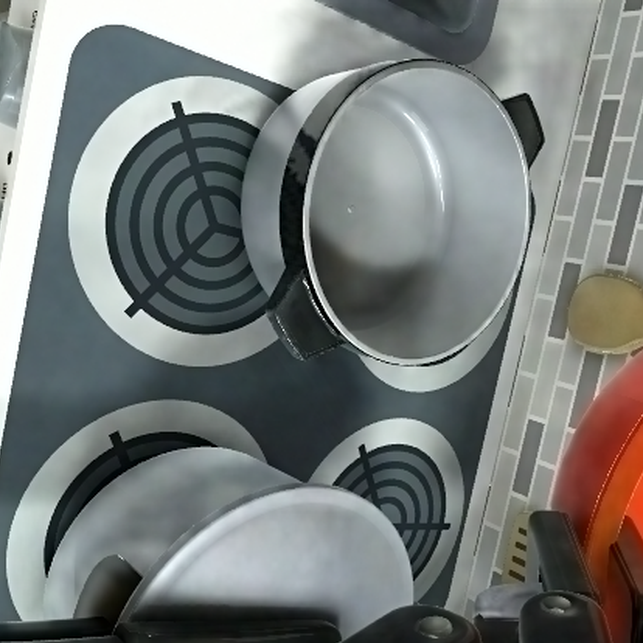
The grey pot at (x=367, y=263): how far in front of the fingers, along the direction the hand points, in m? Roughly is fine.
That'd be 0.26 meters.
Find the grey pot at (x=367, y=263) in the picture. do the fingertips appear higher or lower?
The fingertips are lower in the picture.
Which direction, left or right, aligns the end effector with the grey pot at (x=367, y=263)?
left
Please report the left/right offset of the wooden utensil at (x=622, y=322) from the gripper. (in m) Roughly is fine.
That's 0.07 meters right.
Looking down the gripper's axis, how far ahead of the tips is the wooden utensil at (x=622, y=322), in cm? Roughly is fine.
Roughly 28 centimeters ahead of the tips.
